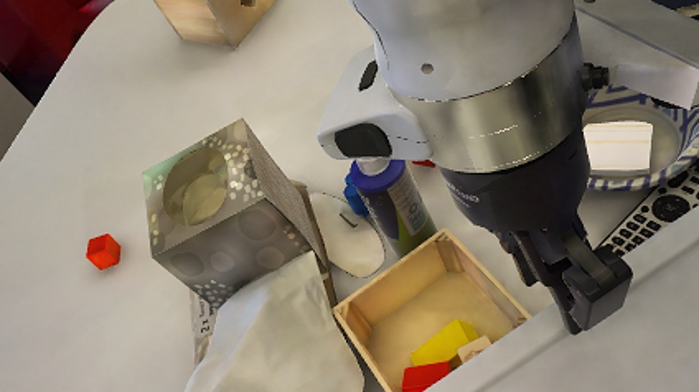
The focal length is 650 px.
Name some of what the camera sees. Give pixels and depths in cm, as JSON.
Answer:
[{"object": "white crumpled paper", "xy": [317, 382], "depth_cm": 55.8}, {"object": "tissue box", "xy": [211, 214], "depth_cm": 54.9}]

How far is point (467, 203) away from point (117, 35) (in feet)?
3.420

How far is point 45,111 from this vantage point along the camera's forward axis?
3.722 feet

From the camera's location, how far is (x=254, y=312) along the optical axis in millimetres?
571

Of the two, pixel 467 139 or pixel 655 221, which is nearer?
pixel 467 139

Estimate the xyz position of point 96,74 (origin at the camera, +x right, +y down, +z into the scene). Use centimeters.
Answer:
(-44.4, -21.2, 114.7)

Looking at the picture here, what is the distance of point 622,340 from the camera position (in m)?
0.427

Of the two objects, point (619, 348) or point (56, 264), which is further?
point (56, 264)

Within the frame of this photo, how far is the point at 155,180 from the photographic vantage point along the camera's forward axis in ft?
1.983

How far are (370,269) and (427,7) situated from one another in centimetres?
46.6

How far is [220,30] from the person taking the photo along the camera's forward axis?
1020mm

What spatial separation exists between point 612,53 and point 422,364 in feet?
1.164

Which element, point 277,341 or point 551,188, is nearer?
point 551,188

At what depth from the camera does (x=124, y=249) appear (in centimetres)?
83.9

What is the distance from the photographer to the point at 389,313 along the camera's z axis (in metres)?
0.633

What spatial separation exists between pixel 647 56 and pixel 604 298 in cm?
12.1

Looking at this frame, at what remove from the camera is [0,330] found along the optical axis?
82.9 centimetres

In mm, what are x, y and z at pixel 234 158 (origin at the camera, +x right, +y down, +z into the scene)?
(-101, -32, 574)
